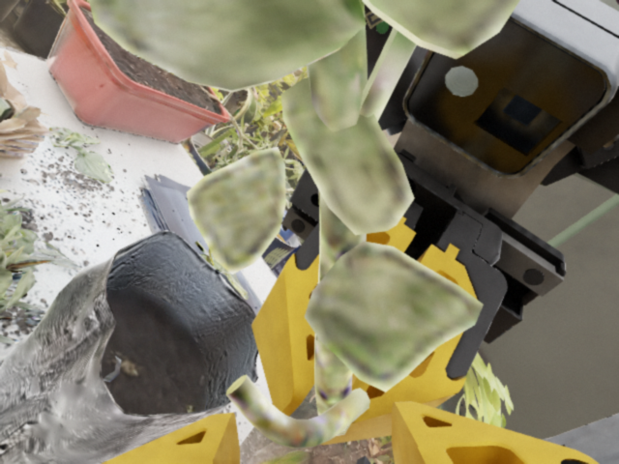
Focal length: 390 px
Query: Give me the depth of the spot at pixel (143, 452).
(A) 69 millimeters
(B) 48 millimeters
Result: A
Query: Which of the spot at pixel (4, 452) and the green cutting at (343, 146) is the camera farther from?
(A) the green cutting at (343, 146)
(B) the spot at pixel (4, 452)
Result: B
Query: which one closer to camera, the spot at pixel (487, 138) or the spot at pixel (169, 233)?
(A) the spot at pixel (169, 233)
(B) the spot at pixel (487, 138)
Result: B
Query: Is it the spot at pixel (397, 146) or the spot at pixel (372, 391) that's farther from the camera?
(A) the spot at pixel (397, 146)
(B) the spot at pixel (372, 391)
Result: A
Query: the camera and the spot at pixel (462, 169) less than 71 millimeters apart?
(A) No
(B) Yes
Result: A
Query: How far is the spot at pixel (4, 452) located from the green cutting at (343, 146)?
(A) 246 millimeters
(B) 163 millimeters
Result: A
